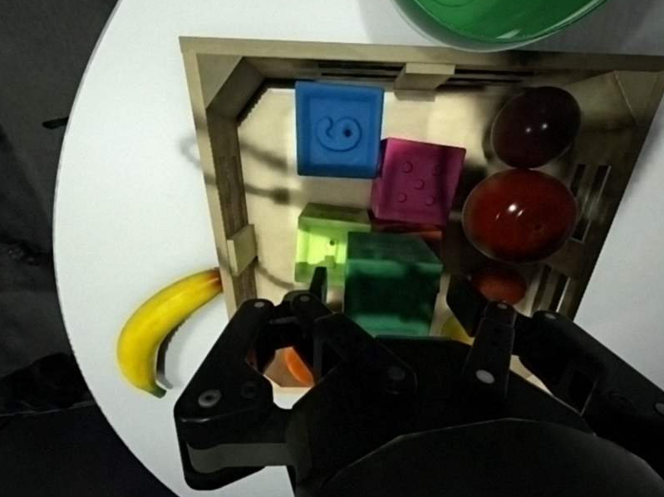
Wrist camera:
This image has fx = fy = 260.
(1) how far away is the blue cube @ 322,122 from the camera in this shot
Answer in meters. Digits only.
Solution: 0.172
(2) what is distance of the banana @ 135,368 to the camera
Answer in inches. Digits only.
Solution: 11.2
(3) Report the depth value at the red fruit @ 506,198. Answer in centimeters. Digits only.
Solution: 17.4
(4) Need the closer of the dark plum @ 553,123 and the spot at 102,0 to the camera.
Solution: dark plum @ 553,123
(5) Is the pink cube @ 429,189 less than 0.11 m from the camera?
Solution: no
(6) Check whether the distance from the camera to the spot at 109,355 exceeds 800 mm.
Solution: no
